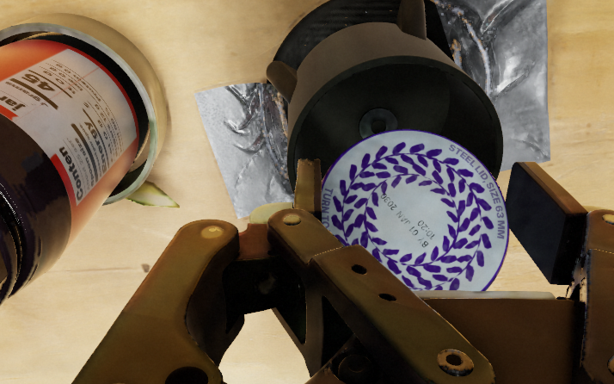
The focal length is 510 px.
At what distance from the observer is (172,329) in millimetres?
87

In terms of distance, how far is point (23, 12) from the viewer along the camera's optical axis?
22.7 cm

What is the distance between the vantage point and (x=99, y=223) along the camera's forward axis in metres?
0.28

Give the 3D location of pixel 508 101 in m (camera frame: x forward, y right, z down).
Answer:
(0.243, 0.097, -0.044)

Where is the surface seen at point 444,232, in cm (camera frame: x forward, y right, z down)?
(16.7, 4.5, 1.3)

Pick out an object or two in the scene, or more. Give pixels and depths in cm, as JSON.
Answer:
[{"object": "tape roll core", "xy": [128, 58], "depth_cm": 21.7}]

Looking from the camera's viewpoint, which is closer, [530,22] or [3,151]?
[3,151]

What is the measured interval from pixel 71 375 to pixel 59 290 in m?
0.07

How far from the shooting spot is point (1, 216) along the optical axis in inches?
5.34

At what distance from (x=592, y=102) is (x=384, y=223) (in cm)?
14.6

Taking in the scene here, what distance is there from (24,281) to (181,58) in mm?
123

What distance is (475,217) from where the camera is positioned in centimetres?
16.9

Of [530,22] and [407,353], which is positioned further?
[530,22]

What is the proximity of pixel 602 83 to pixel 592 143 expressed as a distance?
31mm

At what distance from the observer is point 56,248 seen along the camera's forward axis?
16.2 cm

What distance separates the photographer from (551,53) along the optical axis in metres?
0.23

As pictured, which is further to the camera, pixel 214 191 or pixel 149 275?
pixel 214 191

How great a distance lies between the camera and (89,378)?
7.7 cm
